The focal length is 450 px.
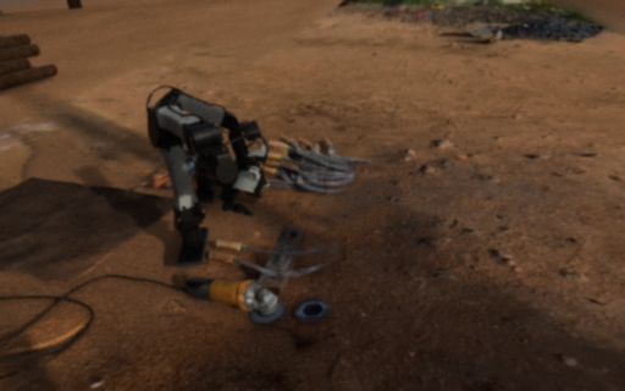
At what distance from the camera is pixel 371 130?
2.576 meters

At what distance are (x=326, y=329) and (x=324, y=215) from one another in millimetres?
632

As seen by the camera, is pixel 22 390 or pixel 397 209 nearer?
pixel 22 390

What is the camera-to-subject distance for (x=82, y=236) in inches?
65.43

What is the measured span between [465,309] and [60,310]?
1112mm

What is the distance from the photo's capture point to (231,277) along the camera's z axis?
1371 mm

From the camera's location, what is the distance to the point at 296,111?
9.826 ft

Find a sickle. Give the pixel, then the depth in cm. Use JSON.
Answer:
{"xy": [217, 244], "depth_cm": 150.9}

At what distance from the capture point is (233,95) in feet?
11.616

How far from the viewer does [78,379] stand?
1.021 m

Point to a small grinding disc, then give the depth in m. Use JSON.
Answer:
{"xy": [322, 310], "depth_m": 1.174}

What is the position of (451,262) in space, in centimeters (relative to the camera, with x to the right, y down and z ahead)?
(41.1, 19.7, 133.2)

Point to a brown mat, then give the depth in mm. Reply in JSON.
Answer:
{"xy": [56, 244], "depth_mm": 1608}

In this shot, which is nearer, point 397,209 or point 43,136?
point 397,209

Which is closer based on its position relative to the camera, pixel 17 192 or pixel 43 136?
pixel 17 192

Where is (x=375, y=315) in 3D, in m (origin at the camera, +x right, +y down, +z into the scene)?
(0.161, 0.308, 1.150)

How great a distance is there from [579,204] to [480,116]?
1.160m

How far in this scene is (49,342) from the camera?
1154 millimetres

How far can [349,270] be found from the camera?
1.359 meters

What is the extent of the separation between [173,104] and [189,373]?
2.310ft
